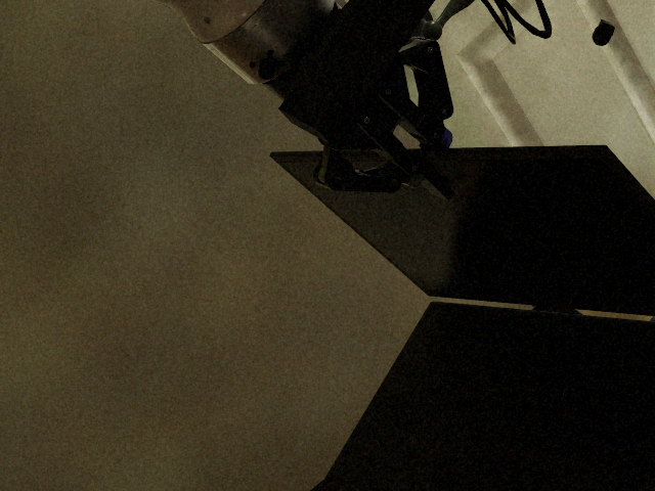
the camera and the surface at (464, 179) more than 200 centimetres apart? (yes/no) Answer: No
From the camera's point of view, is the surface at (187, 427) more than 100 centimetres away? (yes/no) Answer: Yes
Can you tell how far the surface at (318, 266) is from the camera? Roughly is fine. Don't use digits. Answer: Two hundred eleven centimetres
